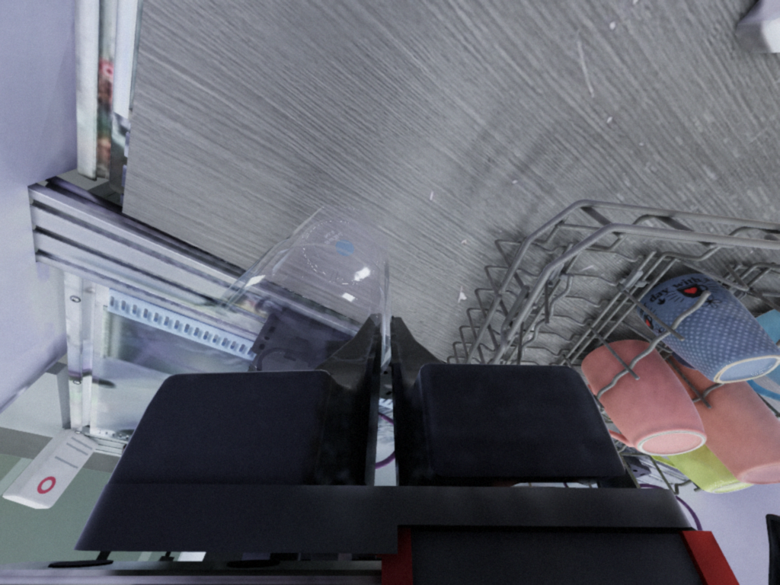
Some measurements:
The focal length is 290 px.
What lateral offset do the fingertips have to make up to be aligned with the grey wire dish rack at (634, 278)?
Right: 0.246 m.

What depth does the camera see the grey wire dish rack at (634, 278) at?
0.284 m.

